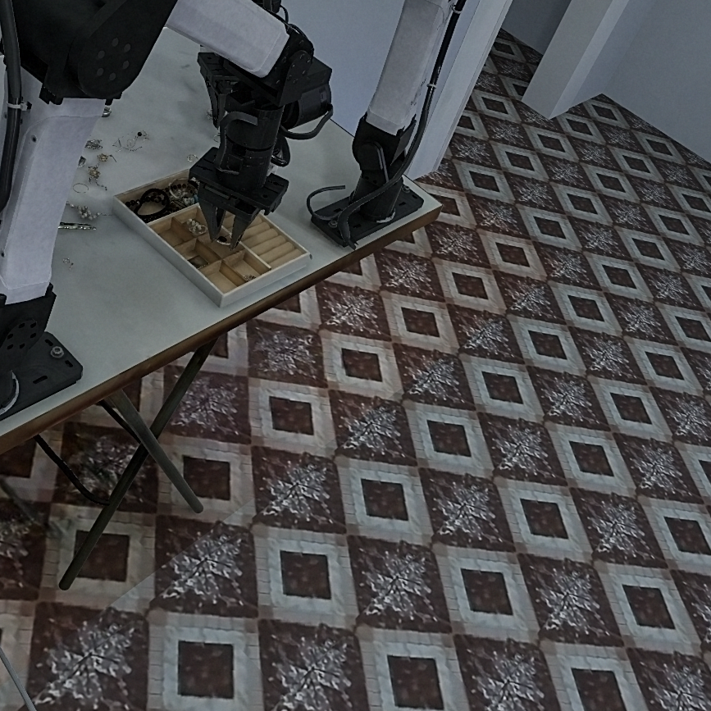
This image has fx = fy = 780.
Determine whether the spot at pixel 483,436 is positioned at a distance of less than 4 feet from the camera. Return a boolean.
Answer:
false
Estimate the extra distance from the camera to the spot at pixel 161,353 compared with the spot at pixel 18,147. Use feet.
Answer:
1.0 feet
Is the spot at pixel 58,528 more distant from the camera than 6.9 feet? Return a boolean.
Answer:
false
how far between the spot at pixel 161,353 and the spot at pixel 18,147
Use feet.
Answer:
1.1 feet
what is distance of the spot at pixel 448,80 to the camera
Use feet.
Answer:
7.8 feet
Report the depth value at the spot at pixel 217,385. Use feet.
Answer:
6.0 feet
Tell me the distance from the camera to the spot at pixel 598,665. Use feet.
Answer:
5.4 feet
